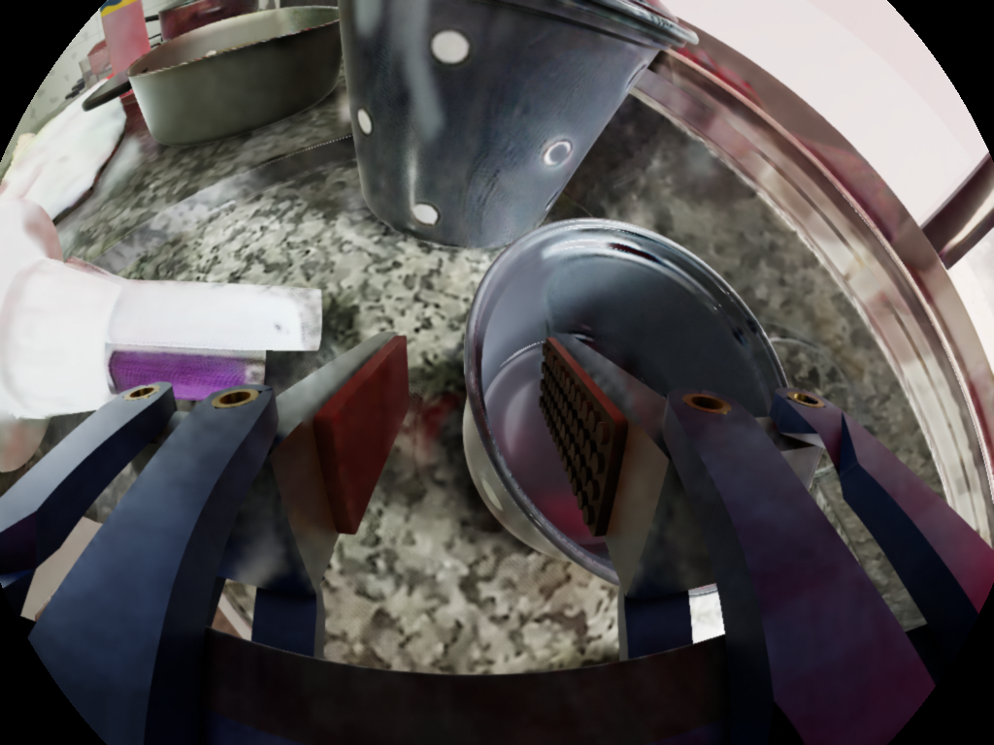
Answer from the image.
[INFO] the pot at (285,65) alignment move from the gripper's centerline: 134 mm to the left; 183 mm up
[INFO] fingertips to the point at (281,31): 437 mm
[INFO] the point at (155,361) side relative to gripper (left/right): Left
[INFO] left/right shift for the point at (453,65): 8 mm to the left
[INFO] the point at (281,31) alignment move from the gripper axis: 208 mm to the left; 304 mm up
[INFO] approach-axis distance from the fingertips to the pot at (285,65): 133 mm
